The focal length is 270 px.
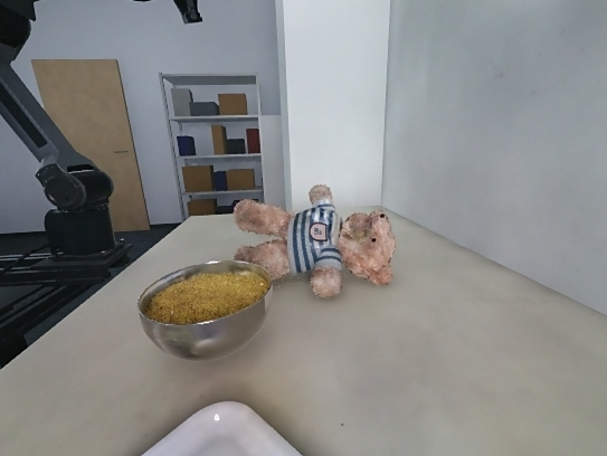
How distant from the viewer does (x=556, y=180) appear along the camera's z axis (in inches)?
15.01

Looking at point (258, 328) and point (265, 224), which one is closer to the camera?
point (258, 328)

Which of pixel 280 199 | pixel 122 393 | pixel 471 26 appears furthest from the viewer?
pixel 280 199

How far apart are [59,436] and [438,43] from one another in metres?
0.871

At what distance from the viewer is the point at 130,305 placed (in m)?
0.391

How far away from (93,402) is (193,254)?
36.4 cm

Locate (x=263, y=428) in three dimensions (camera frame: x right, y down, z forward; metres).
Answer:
(-0.030, 0.148, 0.197)

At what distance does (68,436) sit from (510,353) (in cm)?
41.0

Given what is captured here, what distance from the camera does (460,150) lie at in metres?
0.563

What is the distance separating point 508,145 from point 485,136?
54mm

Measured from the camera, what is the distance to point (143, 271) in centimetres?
50.8

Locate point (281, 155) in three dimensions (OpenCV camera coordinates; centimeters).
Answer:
(-15.9, -51.1, 186.4)

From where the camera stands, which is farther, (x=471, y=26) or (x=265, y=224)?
(x=471, y=26)

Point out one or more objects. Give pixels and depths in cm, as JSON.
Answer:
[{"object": "teddy bear", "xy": [316, 233], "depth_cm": 43.9}]

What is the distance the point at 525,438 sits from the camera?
7.89 inches

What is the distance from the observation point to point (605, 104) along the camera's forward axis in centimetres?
31.9

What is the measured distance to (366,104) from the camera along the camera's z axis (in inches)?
35.97

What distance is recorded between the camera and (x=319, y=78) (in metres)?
0.874
